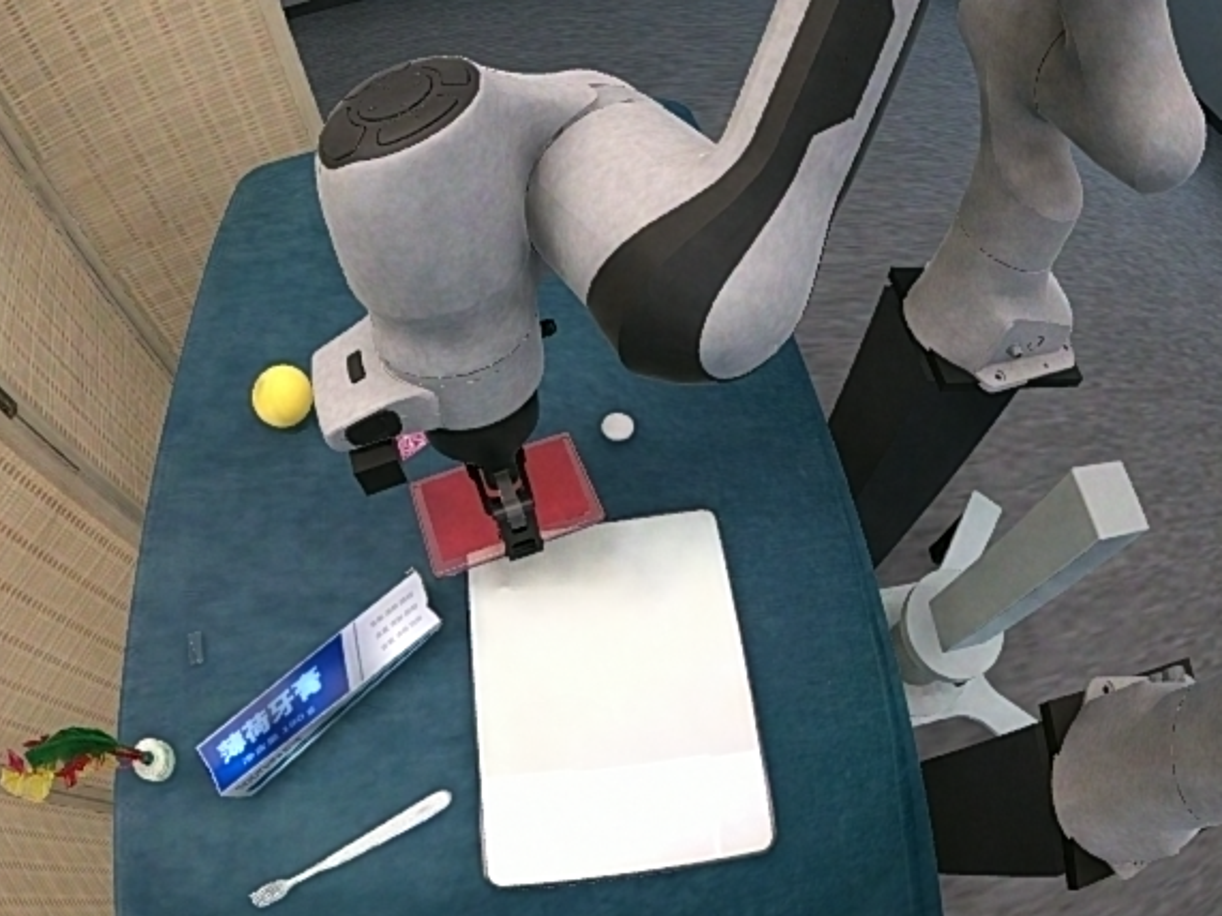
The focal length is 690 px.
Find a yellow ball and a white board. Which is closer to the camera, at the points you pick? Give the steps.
Yellow ball: at (277, 388), depth ≈ 62.7 cm
White board: at (585, 758), depth ≈ 50.0 cm
Depths: 50.0 < 62.7
Answer: white board
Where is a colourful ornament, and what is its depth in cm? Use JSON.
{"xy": [41, 752], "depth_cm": 37.7}
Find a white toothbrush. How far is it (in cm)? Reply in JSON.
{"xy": [270, 891], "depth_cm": 46.5}
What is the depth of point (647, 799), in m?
0.48
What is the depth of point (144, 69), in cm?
76.3
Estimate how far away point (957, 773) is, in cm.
60.0
